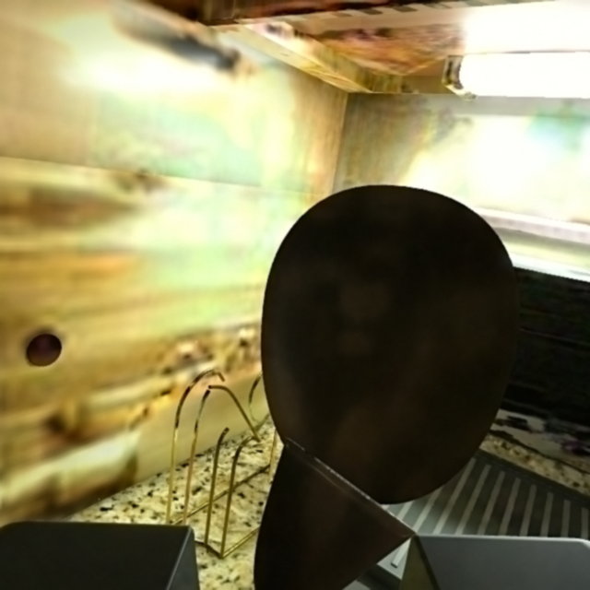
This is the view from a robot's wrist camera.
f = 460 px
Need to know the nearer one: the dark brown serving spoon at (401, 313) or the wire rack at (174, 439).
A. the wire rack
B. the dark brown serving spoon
B. the dark brown serving spoon
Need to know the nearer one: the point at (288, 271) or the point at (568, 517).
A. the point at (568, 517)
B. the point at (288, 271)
B. the point at (288, 271)
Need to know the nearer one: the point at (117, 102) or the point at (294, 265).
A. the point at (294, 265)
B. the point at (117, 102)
A. the point at (294, 265)
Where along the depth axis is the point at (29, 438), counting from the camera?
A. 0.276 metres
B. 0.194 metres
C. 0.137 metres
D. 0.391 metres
D. 0.391 metres
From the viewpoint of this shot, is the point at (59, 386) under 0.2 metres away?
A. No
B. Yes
A. No
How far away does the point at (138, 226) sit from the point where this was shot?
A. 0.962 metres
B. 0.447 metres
B. 0.447 metres
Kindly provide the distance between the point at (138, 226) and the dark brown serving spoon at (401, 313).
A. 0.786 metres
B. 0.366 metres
B. 0.366 metres
